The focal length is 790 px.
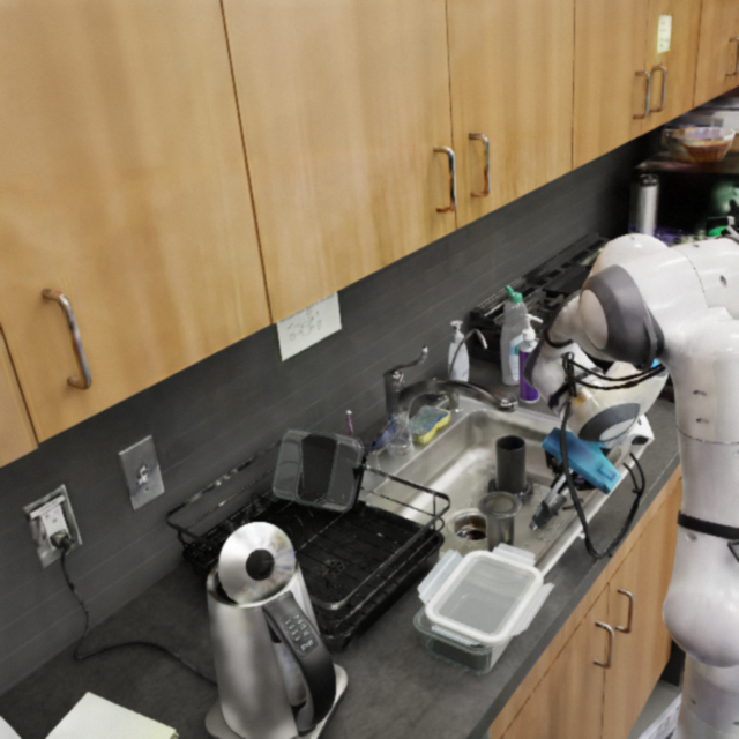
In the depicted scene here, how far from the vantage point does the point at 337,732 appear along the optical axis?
1061 mm

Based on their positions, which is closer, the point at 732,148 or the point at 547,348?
the point at 547,348

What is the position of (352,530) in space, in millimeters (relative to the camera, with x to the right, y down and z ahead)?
(-30, 286, 1403)

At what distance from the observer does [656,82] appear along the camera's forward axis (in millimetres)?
1946

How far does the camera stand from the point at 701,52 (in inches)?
85.15

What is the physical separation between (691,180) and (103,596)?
198.8 cm

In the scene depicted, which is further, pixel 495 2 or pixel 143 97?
pixel 495 2

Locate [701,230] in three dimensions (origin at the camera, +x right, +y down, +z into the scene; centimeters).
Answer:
(100.7, -42.2, 239.7)

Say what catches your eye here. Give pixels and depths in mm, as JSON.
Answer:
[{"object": "black dish rack", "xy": [368, 554], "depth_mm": 1342}, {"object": "tap handle", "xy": [390, 378], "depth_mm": 1597}, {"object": "cabinet door", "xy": [567, 701], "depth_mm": 1424}, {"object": "silver electric kettle", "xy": [285, 686], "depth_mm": 1002}]

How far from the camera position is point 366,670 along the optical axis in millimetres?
1153

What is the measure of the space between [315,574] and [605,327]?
66.3 centimetres

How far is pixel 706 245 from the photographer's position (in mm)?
854

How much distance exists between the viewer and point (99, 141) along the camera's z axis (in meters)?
0.79

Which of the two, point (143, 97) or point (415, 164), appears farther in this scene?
point (415, 164)

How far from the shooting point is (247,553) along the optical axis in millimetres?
969

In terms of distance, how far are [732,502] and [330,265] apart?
594 mm

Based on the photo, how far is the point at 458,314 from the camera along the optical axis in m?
2.00

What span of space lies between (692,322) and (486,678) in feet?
1.96
